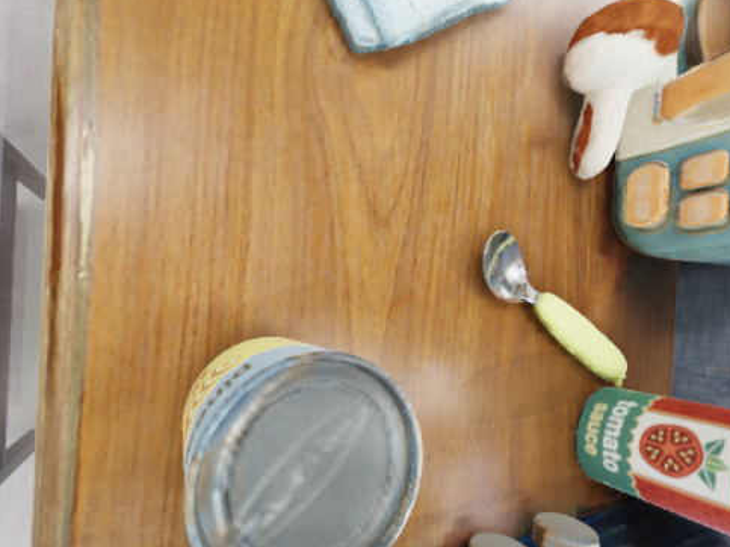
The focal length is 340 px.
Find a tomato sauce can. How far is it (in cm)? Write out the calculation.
Position in the image: (697, 466)
Edge pixels: (687, 518), (707, 403)
Apparent size = √((707 − 687)² + (518 − 403)²) = 117 px
True size ≈ 6.2 cm
Depth = focal length × true size ÷ apparent size = 340 × 6.2 ÷ 117 = 18.0 cm
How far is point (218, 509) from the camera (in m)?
0.081
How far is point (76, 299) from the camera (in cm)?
11.2
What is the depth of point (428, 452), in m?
0.173
